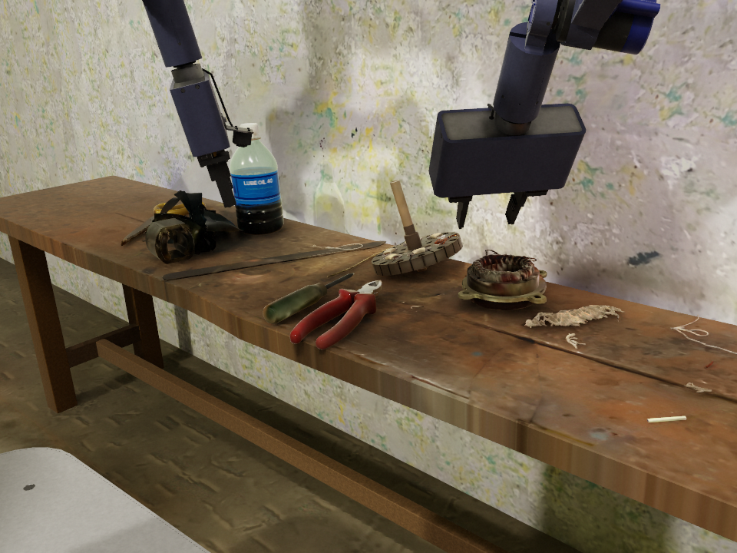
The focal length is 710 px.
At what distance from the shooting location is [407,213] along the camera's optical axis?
38.99 inches

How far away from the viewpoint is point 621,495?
3.432ft

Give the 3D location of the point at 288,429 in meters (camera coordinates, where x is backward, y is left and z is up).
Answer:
(-1.526, 0.169, -0.326)

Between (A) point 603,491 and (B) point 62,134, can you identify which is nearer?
(A) point 603,491

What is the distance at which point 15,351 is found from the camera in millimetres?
1972

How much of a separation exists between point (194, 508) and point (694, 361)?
92.8 centimetres

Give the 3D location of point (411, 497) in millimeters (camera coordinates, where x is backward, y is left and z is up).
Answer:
(-1288, -78, -400)

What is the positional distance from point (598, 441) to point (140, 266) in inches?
29.51

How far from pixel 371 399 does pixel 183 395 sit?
37.7cm

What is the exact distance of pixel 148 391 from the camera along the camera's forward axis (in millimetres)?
1720

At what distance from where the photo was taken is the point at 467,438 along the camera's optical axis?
49.10 inches

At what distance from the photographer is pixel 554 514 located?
1150mm

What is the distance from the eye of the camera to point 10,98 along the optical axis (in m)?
2.290

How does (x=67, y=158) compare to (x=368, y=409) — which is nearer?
(x=368, y=409)

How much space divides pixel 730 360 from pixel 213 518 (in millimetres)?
915

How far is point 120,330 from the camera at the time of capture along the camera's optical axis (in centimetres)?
172.8

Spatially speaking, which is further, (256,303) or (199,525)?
(199,525)
